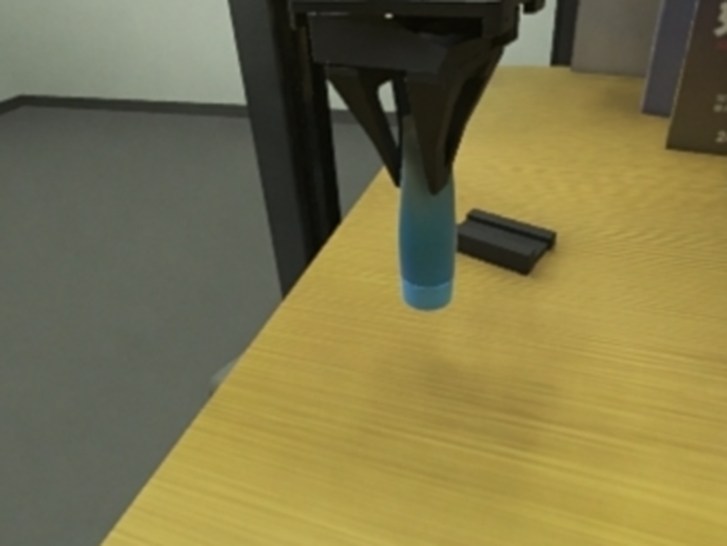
Depth-wise, the black holder at (483,228) exceeds pixel (601,435) by 17.5 centimeters.
The camera sees pixel (178,437) at a depth of 127.3 centimeters.
The z-distance from the camera to pixel (593,285) is 43.3 centimeters.
From the viewpoint of this photo, pixel (274,395) is 36.6 centimeters away.
The distance from pixel (47,342) to the black holder at (483,228) is 150.8 centimeters.
Between pixel (47,342) and pixel (215,513), the one that lies farther from the camera is pixel (47,342).
Relative to the camera, pixel (184,308) sits at a depth of 165.5 centimeters.
